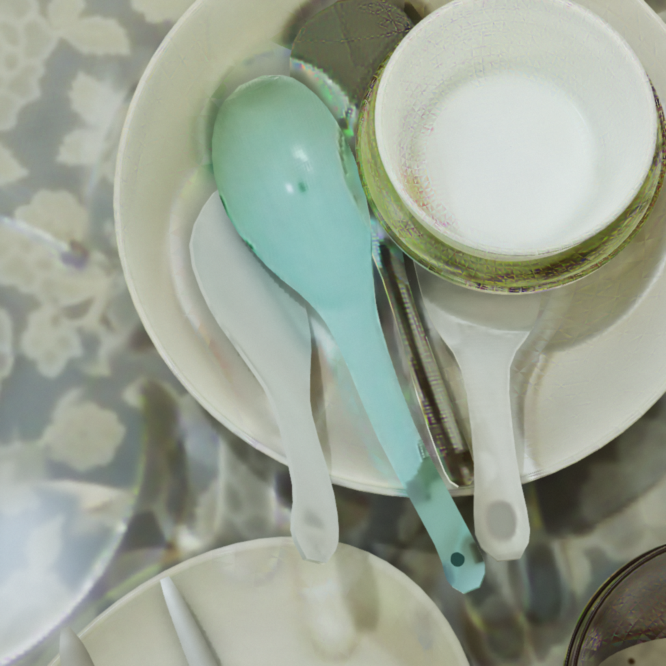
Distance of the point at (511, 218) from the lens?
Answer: 75.0 centimeters
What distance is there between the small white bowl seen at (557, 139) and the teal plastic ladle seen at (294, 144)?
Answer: 10.4 centimeters
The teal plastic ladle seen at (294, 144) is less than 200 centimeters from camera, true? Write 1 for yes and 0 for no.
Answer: 1
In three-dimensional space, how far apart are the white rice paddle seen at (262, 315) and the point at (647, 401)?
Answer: 15.4 centimeters
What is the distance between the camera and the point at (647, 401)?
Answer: 71.3 centimeters
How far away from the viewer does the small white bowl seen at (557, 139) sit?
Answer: 75.7 centimeters
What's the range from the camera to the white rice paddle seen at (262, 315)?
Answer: 76.8 centimeters
